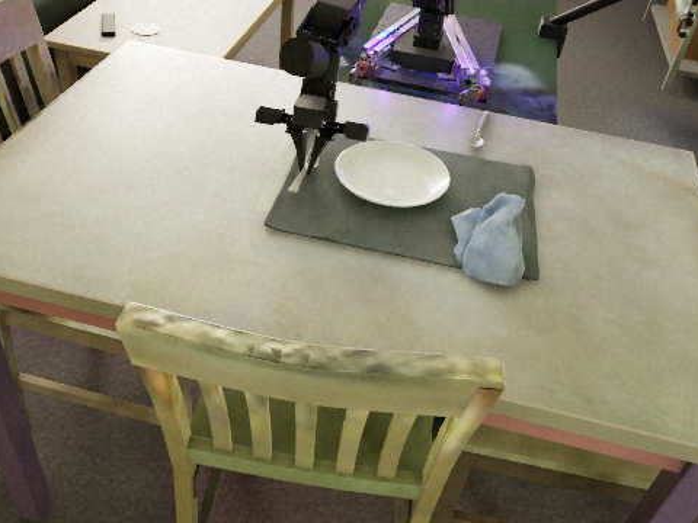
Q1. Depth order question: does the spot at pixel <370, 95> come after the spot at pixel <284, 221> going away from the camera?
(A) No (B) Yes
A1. (B) Yes

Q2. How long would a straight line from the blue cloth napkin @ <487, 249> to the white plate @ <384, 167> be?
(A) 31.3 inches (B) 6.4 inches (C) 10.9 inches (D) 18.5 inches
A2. (C) 10.9 inches

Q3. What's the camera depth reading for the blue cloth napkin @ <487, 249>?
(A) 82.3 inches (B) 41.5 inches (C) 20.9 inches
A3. (B) 41.5 inches

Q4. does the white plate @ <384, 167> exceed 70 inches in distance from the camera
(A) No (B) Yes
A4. (A) No

